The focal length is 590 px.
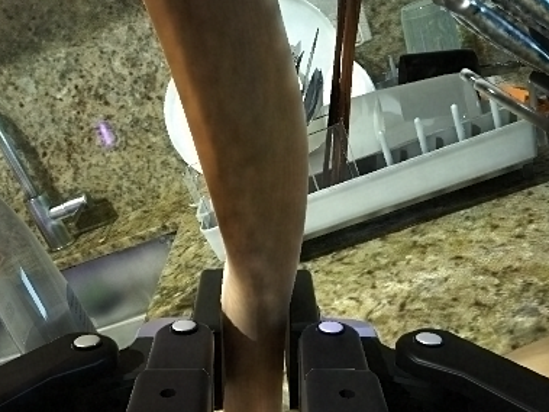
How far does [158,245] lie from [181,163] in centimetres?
16.7

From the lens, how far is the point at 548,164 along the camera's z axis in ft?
2.297

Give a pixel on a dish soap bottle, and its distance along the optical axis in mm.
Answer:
(12, 272), 476 mm

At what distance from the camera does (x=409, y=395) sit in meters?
0.110

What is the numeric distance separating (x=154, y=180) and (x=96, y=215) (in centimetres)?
13.9

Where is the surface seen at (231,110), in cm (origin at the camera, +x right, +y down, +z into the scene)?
(-0.7, -1.5, 9.2)

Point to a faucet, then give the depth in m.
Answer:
(35,206), 1.037 m

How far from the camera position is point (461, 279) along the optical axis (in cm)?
56.3

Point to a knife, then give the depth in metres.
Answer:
(536, 54), 0.435 metres

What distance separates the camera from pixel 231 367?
0.462 ft

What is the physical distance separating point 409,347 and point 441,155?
1.748ft

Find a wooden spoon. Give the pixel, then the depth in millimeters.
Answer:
(244, 61), 93 millimeters

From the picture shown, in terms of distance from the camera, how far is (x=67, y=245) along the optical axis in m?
1.073

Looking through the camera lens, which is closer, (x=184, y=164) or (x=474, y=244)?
(x=474, y=244)

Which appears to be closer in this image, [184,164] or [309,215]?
[309,215]

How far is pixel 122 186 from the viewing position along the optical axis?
109.8 centimetres

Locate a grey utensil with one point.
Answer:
(317, 108)

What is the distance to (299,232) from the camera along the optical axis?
0.122 m

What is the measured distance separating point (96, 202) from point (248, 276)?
3.453ft

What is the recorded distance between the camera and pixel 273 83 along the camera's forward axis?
10.0 cm

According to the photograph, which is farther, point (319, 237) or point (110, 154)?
point (110, 154)

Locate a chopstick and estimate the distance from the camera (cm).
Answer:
(341, 108), 61.5 cm

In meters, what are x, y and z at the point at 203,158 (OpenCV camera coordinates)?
(-0.011, -0.007, 0.093)
